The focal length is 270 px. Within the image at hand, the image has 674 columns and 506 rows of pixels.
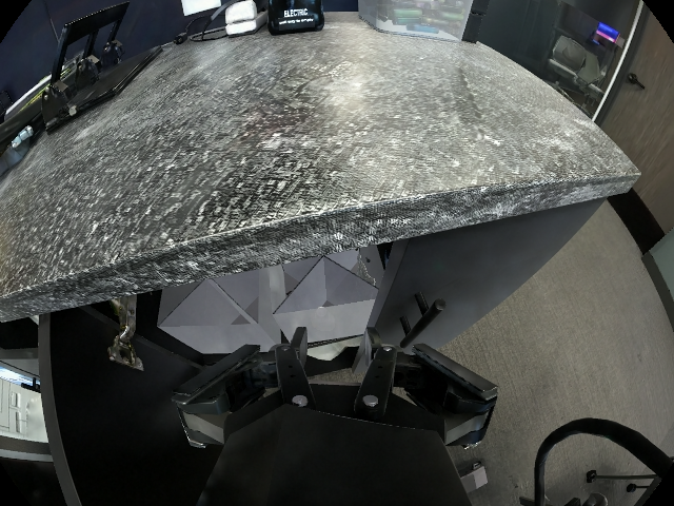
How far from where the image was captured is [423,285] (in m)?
0.264

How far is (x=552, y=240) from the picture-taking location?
0.280 metres

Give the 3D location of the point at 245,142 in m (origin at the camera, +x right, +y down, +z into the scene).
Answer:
(-0.055, -0.066, 0.149)

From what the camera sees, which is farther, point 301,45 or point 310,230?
point 301,45

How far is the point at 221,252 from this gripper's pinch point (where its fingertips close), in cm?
10.9

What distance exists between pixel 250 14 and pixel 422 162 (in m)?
0.412

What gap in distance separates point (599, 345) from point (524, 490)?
2.581 ft

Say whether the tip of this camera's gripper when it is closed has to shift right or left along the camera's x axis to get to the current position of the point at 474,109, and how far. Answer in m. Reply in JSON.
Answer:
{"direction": "right", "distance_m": 0.112}

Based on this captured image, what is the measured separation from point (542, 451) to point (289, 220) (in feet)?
0.488

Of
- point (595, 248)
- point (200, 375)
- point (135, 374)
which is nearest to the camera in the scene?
point (200, 375)

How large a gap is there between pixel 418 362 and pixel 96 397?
0.805 feet

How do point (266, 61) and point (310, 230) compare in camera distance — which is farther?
point (266, 61)

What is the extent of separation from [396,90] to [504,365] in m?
1.061

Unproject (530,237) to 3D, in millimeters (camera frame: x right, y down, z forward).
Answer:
(210, -17, 245)

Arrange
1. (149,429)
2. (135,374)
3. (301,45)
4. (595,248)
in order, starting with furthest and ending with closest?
1. (595,248)
2. (301,45)
3. (135,374)
4. (149,429)

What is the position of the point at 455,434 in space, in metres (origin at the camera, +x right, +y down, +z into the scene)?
(0.048, 0.073, 0.086)

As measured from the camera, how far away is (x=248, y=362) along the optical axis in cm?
13.2

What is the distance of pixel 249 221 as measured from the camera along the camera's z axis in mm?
115

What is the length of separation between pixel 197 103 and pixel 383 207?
0.609ft

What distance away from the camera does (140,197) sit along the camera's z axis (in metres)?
0.127

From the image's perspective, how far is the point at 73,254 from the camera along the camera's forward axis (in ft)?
0.347

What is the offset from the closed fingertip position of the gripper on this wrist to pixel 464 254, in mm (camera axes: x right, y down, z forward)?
(116, -62, 37)

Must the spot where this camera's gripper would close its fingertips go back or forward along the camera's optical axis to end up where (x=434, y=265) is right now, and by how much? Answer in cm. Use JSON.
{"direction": "forward", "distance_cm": 3.7}

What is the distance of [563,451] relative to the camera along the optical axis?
622 mm

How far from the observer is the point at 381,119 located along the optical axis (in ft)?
0.532

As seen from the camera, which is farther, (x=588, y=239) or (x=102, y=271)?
(x=588, y=239)

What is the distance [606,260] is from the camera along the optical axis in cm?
110.4
